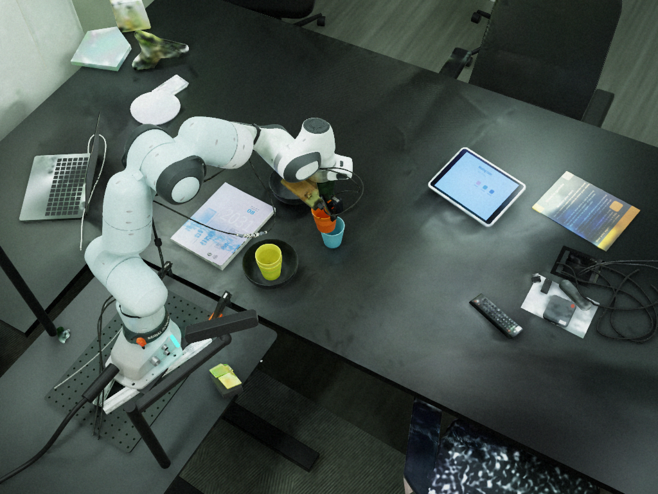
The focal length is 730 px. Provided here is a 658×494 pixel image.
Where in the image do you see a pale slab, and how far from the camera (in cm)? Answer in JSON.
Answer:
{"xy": [92, 53], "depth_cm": 286.5}

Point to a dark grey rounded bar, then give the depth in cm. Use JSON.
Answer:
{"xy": [569, 289], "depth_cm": 217.3}

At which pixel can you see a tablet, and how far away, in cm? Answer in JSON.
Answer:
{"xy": [466, 170], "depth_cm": 240.1}

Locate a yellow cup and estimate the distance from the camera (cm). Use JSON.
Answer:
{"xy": [273, 252], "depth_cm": 221.7}

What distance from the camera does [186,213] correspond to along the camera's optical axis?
2.409 m

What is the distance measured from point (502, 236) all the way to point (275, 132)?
83.7cm

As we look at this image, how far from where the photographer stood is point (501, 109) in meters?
2.642

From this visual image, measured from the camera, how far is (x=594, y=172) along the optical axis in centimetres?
245.6

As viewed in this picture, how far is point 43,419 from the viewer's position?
1.983m

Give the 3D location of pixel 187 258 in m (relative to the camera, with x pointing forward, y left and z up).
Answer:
(2.305, 0.446, -0.035)

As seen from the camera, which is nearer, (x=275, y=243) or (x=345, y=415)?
(x=275, y=243)

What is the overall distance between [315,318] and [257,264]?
236mm

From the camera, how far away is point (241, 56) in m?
2.854

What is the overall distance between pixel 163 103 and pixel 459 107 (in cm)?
108.8

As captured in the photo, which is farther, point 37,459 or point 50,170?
point 50,170

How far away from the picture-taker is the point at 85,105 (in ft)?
8.940

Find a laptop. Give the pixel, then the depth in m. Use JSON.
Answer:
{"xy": [51, 195], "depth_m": 2.459}

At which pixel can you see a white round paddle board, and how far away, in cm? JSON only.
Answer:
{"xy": [156, 101], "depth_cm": 271.6}

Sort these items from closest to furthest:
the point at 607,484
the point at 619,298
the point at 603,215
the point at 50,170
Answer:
the point at 607,484, the point at 619,298, the point at 603,215, the point at 50,170

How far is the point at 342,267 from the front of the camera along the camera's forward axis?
2.265 metres

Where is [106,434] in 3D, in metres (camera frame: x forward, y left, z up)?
(1.943, 0.589, -0.497)

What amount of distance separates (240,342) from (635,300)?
45.99 inches

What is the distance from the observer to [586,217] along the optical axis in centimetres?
234.2
